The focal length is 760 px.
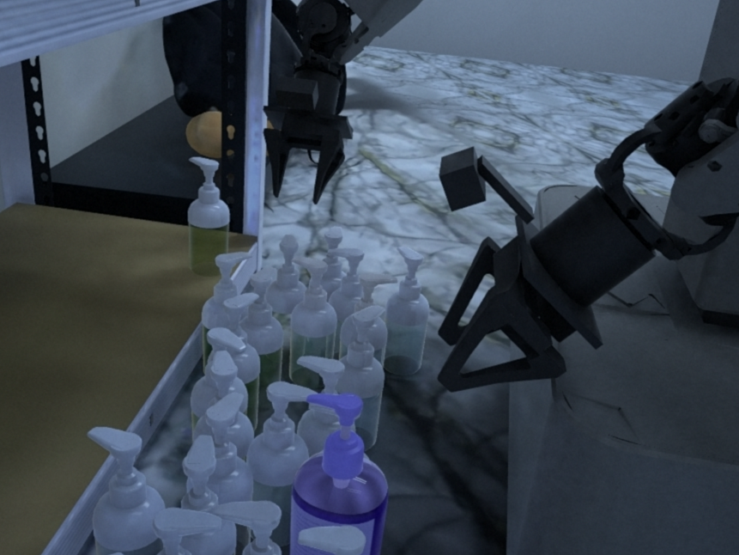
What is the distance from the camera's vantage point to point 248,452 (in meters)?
0.666

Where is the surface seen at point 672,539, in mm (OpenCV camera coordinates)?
(184, 159, 464)

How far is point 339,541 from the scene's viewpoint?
0.494 m

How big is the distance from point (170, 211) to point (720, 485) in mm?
953

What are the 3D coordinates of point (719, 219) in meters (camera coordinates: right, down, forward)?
(0.205, -0.034, 0.443)

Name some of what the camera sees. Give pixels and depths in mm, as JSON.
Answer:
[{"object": "pump bottle", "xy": [398, 319], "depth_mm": 922}]

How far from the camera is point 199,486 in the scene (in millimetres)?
558

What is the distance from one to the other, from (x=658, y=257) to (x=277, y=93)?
0.433 meters

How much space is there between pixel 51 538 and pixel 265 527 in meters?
0.215

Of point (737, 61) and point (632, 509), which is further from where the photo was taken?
point (737, 61)

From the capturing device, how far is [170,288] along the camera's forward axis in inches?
39.32

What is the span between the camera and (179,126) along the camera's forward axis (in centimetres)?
155.6

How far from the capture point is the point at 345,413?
0.545m

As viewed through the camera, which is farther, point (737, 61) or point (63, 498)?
point (63, 498)

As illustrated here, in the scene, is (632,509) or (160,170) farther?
(160,170)

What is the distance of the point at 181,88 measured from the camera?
1.338 meters

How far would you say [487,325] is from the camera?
46.3cm

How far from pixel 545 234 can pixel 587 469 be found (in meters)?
0.146
